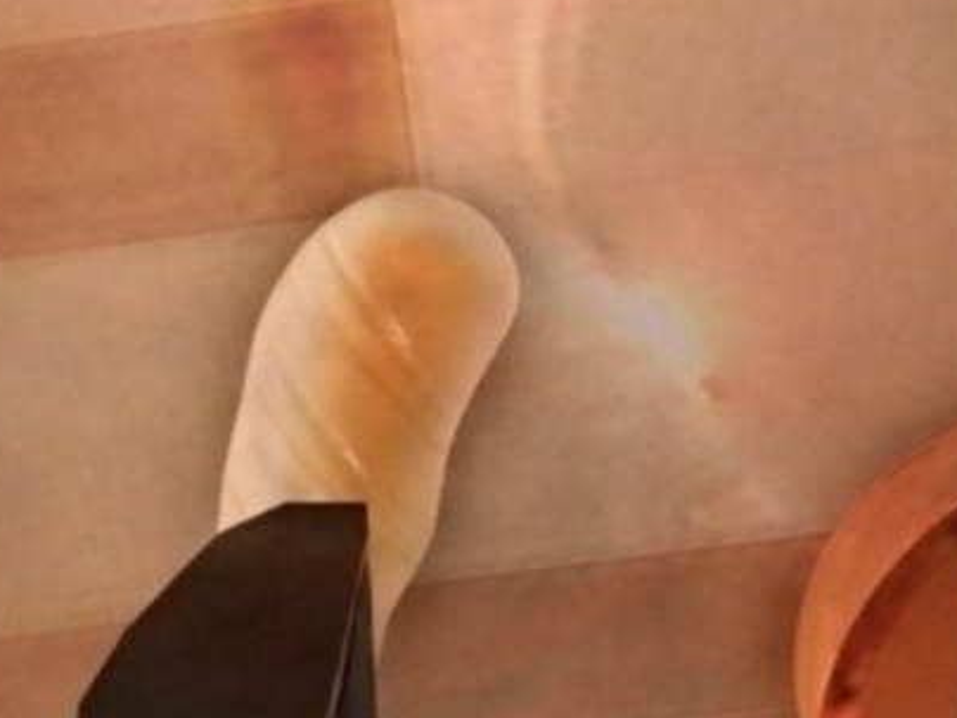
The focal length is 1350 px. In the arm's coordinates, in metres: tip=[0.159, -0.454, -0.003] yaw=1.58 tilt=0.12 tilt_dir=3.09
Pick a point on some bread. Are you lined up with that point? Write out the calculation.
Bread: pixel (422, 325)
Spot straight below the gripper: (595, 389)
Offset right in the picture ≈ -0.026 m
Offset up in the picture ≈ 0.014 m
Picture right, in the arm's axes = (cos(yaw), sin(yaw)) = (cos(1.58), sin(1.58)) = (-0.009, 1.000)
Picture up, in the arm's axes = (-sin(yaw), cos(yaw)) = (-1.000, -0.009)
Move = offset right · picture right + offset up · picture up = -0.026 · (-0.009, 1.000) + 0.014 · (-1.000, -0.009) = (-0.014, -0.026) m
Target = tip + move = (0.159, -0.454) + (-0.014, -0.026) = (0.145, -0.480) m
Length of the move = √((-0.014)² + (-0.026)²) = 0.030 m
Lined up (within 0.02 m)? 0.030 ≥ 0.02, so no
